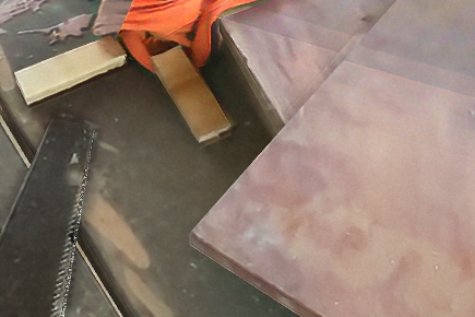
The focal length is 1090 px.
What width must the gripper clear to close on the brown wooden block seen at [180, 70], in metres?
About 0.029 m.
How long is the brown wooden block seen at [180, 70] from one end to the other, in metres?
Maybe 0.077 m.
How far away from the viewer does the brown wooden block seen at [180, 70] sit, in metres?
It's about 0.798 m away.
